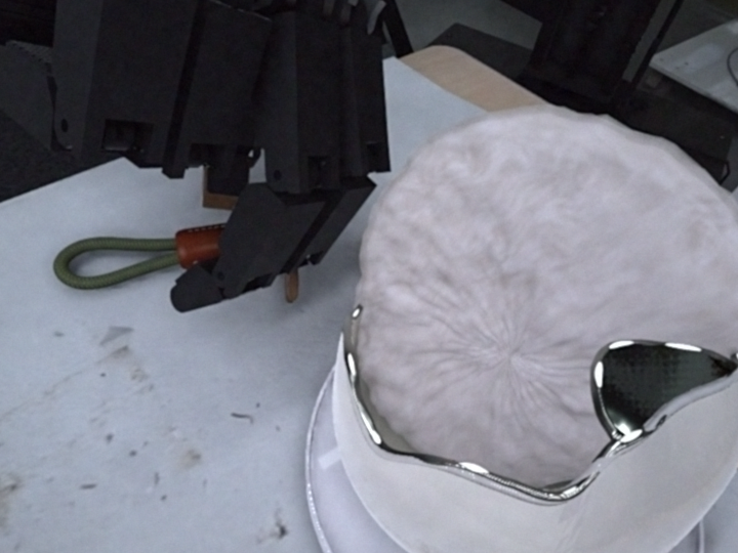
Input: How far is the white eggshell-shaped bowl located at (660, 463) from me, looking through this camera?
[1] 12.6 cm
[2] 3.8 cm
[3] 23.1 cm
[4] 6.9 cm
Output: 1
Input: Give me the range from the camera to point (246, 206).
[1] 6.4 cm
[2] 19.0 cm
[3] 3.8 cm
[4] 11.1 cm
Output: 2
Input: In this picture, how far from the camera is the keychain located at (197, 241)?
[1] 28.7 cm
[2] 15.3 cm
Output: 1
